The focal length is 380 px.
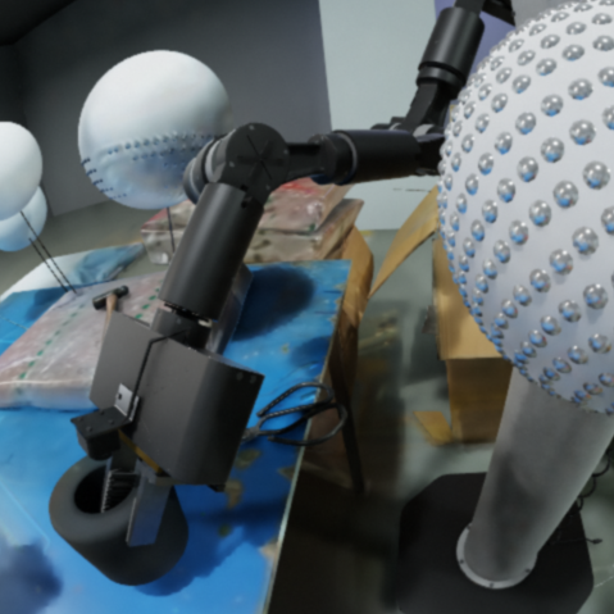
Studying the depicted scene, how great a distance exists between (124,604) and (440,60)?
0.775 meters

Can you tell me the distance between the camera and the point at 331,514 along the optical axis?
99.1 cm

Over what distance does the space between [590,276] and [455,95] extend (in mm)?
557

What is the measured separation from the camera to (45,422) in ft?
1.650

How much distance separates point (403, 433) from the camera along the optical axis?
3.920 ft

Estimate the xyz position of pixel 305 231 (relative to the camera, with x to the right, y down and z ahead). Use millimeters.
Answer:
(-4, -163, 821)

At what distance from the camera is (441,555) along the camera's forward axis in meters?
0.772

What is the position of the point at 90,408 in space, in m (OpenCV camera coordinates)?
(-0.328, 0.145, 0.501)

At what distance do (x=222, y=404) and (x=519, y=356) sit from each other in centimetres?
15.1

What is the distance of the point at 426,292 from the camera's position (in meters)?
1.917

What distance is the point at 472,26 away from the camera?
0.458m

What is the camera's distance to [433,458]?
1.085 metres

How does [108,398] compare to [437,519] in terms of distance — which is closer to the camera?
[108,398]

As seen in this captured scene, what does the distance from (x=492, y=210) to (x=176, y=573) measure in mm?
372

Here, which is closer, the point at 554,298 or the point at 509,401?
the point at 554,298

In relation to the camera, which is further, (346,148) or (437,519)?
(437,519)

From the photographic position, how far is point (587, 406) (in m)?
0.124
